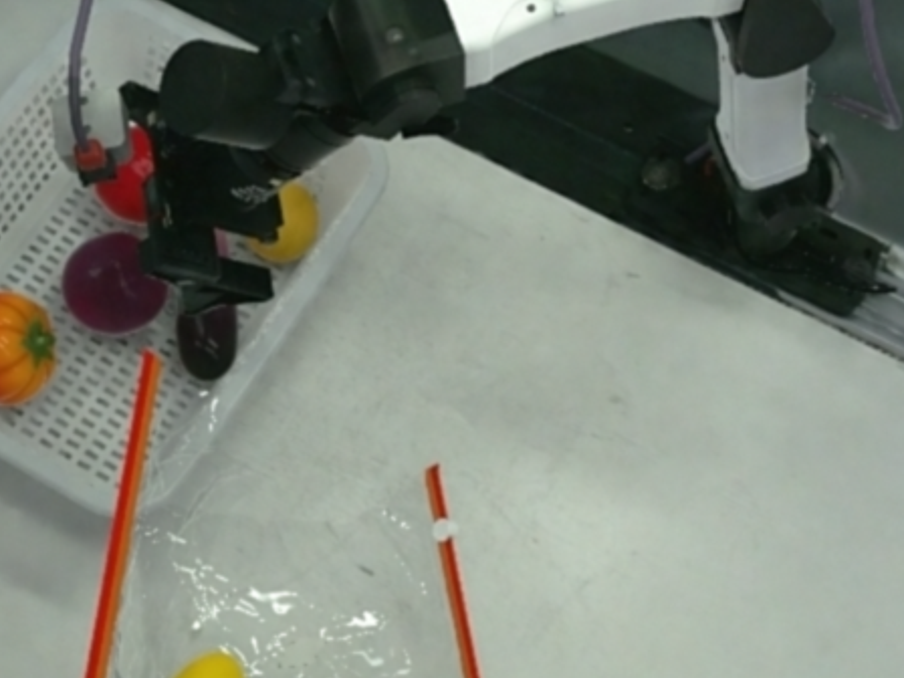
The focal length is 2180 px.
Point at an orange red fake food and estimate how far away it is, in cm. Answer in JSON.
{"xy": [9, 335], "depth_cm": 152.6}
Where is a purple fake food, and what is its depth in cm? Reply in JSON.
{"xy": [87, 293], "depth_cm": 157.1}
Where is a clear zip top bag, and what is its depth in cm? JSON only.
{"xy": [150, 610], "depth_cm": 141.1}
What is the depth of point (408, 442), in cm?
162.2
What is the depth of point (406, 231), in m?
1.698
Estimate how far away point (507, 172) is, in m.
1.735
